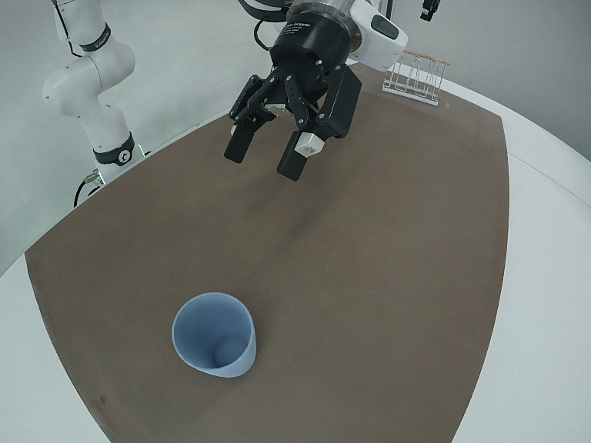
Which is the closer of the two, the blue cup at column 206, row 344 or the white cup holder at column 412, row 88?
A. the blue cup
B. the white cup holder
A
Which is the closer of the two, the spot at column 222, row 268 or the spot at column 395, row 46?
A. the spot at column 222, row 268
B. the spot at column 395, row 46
B
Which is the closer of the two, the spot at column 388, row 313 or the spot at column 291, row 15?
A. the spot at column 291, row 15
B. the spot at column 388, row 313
A
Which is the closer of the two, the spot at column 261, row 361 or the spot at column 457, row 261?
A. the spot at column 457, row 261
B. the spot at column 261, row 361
B
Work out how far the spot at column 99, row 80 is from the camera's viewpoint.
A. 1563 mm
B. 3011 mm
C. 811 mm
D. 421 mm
D
